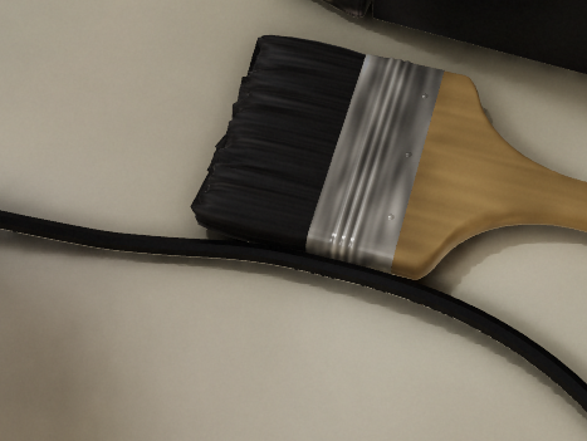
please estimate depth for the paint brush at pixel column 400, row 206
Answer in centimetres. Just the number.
36.7

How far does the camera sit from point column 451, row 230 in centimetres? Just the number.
36.2

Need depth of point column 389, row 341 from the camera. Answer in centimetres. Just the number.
35.9

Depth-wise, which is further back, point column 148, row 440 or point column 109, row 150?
point column 109, row 150

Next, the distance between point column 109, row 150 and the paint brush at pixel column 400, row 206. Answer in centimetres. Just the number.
12.9

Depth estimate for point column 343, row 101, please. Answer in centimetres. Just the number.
39.3

